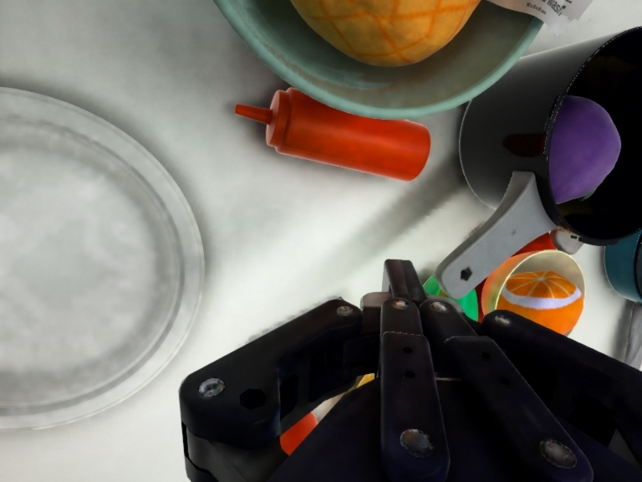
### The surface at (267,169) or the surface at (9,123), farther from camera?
The surface at (267,169).

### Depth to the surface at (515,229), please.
Around 21.2 cm.

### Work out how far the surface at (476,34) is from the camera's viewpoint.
Around 19.2 cm.

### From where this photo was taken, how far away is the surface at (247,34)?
Around 13.8 cm.

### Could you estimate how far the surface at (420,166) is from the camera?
Around 23.3 cm.

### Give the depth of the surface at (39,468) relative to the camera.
Around 24.0 cm.

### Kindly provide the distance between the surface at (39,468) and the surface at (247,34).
Around 27.7 cm.

